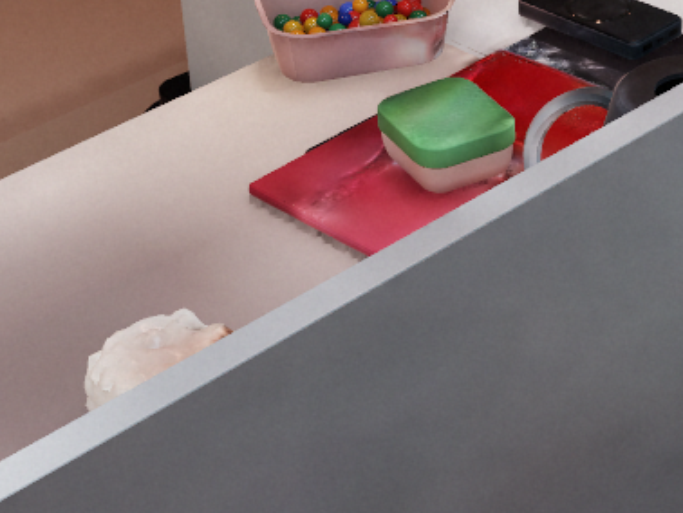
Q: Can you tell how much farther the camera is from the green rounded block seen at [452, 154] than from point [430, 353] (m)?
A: Close to 0.59 meters.
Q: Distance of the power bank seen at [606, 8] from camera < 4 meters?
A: yep
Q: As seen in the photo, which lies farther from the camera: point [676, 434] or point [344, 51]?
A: Farther: point [344, 51]
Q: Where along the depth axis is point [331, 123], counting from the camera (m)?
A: The depth is 1.51 meters.
